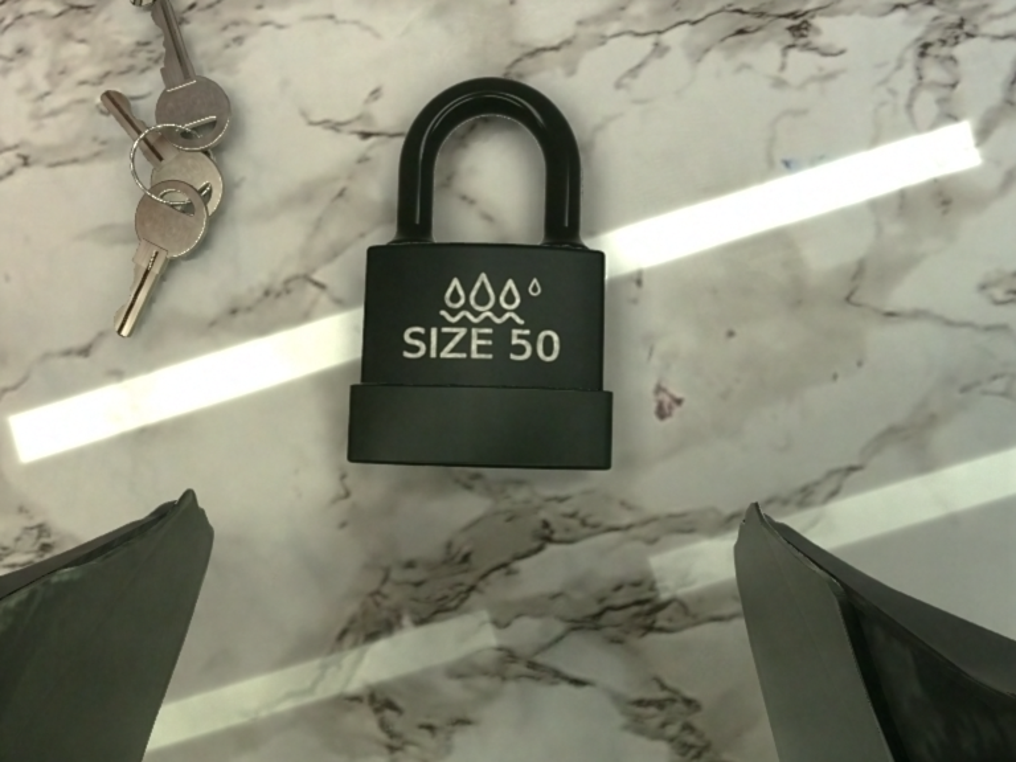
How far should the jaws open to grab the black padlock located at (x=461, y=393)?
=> The black padlock located at (x=461, y=393): about 52 mm.
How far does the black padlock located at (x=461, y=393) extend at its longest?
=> I'd say 88 mm.
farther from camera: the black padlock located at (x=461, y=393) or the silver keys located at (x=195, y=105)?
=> The silver keys, I'd say.
